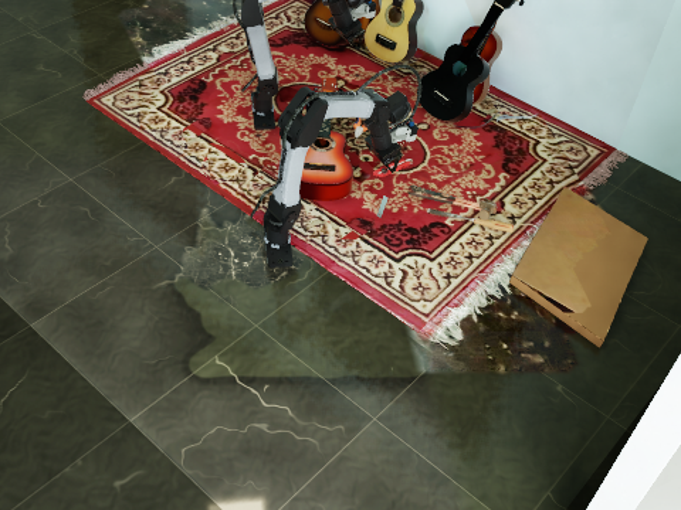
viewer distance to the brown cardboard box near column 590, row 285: 2.2 metres.
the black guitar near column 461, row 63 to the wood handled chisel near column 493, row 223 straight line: 0.7 metres.
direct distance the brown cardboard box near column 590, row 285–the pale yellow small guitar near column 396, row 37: 1.2 metres.
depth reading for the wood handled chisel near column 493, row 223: 2.3 metres.
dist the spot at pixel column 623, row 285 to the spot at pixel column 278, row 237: 1.0 metres.
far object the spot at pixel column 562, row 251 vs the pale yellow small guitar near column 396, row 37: The pale yellow small guitar near column 396, row 37.
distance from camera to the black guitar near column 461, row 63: 2.7 metres.
